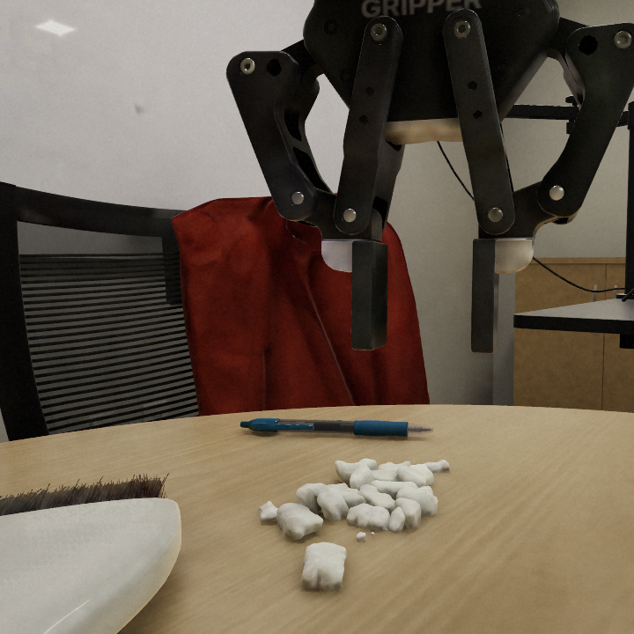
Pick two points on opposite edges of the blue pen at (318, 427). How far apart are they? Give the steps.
Real size ~ 14.4 cm
Edge pixels: (240, 426), (433, 429)
Apparent size = sqrt((433 - 240)**2 + (429 - 426)**2) = 193 px
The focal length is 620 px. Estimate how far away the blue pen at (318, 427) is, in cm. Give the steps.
Depth = focal length * real size / apparent size = 620 * 14.4 / 193 = 46.3 cm
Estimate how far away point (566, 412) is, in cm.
53.3
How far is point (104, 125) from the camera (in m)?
1.39
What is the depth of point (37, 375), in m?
0.62
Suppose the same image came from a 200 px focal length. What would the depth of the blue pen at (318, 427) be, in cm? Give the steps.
Depth = focal length * real size / apparent size = 200 * 14.4 / 193 = 14.9 cm
